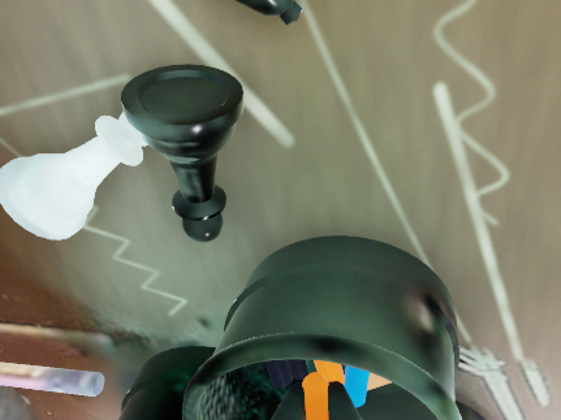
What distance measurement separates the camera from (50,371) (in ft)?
0.465

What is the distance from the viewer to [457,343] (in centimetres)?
11.0

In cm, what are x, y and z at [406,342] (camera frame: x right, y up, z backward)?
(2.6, -2.8, -9.2)

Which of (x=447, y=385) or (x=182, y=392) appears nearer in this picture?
(x=447, y=385)

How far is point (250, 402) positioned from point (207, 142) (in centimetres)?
8.0

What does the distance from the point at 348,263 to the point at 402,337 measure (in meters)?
0.021

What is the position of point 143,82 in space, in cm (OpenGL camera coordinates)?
(-2.7, 2.5, -9.3)

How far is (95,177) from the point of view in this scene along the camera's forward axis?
10.6 centimetres

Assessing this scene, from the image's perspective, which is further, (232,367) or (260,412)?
(260,412)

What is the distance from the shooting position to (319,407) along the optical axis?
97 millimetres

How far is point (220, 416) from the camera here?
11.8 cm

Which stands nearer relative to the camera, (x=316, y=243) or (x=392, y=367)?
(x=392, y=367)

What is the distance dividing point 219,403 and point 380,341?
0.172 feet

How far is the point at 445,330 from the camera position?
0.350ft

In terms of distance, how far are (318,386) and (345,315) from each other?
18 millimetres

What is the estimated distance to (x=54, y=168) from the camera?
104mm

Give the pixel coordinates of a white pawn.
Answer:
(39,196)

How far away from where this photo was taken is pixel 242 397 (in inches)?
5.03
